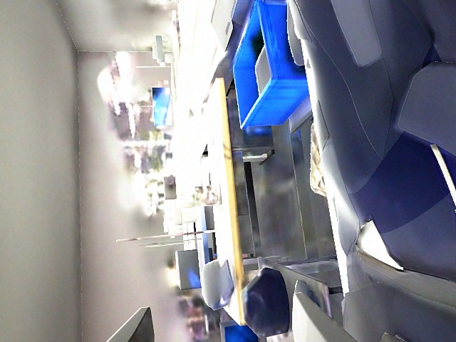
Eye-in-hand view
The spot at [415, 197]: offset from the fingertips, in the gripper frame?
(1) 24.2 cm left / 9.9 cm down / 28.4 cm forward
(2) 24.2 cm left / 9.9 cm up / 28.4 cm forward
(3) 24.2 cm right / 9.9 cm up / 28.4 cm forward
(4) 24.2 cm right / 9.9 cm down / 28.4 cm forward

(4)

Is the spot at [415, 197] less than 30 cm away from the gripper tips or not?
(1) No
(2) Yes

(1)

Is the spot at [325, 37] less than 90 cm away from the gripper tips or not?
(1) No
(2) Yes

(2)

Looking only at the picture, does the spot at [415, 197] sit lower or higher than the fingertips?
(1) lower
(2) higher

(2)

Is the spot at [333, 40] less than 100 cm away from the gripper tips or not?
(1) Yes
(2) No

(1)

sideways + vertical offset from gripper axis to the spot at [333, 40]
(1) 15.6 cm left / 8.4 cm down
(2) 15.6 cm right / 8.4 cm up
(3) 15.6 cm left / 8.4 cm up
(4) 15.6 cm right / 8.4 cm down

(2)

